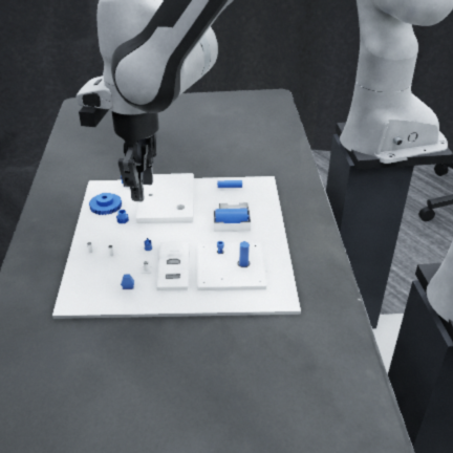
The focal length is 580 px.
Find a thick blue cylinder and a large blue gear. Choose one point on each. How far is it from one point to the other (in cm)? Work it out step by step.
Thick blue cylinder: pixel (224, 215), depth ≈ 104.5 cm
Large blue gear: pixel (98, 201), depth ≈ 111.3 cm
Difference in the image plane ≈ 24.0 cm
Depth difference = 111.3 − 104.5 = 6.8 cm
Total distance = √(difference in the image plane² + depth difference²) = √(24.0² + 6.8²) = 24.9 cm
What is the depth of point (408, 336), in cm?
98.3
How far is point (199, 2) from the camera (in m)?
0.674
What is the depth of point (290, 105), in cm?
147.0
